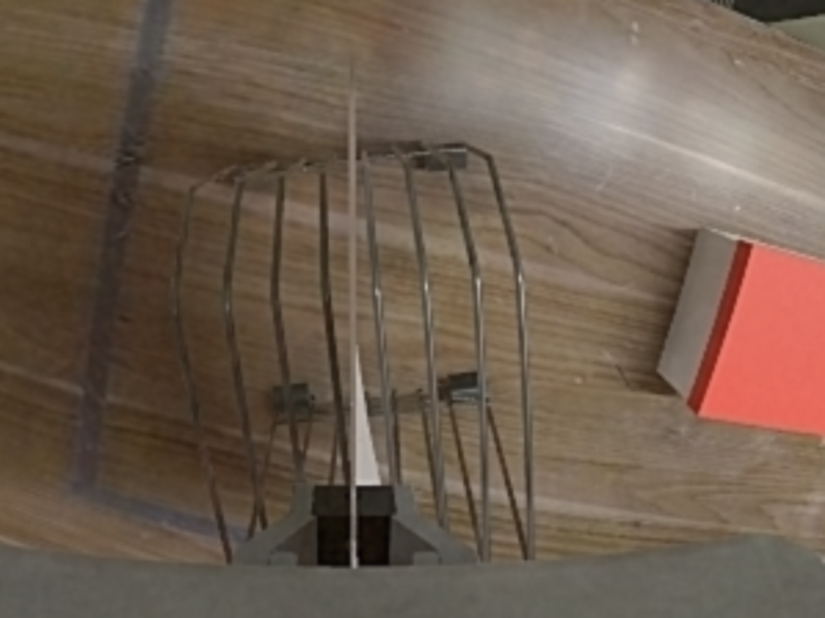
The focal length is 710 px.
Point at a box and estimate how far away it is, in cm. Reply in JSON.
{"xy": [693, 335], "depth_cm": 44.7}
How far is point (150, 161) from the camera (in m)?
0.472
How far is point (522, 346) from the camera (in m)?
0.271
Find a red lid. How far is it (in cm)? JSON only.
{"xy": [779, 360], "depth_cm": 40.5}
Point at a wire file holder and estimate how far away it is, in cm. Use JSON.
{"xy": [473, 387], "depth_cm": 48.2}
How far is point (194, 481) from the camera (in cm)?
52.4
